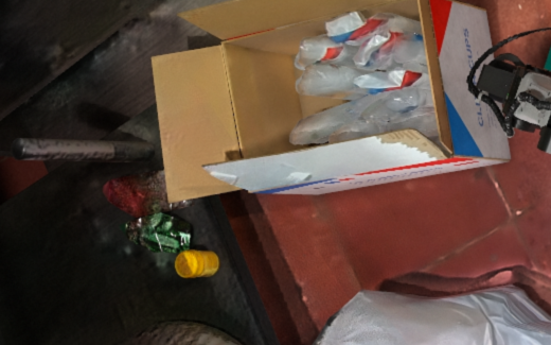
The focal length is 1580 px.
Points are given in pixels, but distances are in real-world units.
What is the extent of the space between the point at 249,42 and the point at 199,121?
152 mm

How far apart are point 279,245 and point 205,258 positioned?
19.6cm

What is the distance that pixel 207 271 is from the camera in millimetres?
2573

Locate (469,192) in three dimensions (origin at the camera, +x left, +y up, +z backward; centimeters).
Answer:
(-31.3, -3.2, -253.6)

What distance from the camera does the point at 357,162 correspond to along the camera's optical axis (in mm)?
2353

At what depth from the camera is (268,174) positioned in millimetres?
2417

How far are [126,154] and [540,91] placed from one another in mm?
854

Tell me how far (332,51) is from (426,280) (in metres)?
0.409

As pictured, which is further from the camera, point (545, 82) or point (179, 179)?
point (179, 179)

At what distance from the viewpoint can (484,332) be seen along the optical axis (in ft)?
7.666

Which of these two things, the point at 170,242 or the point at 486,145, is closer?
the point at 486,145

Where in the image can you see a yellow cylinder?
(187, 262)

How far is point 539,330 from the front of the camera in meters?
2.334

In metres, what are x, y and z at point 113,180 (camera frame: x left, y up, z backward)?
(0.273, -0.014, -2.665)

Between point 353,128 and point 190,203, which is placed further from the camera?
point 190,203

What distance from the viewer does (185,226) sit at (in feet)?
8.584

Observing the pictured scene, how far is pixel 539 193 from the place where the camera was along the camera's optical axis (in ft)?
8.115

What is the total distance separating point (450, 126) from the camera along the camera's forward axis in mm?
2321
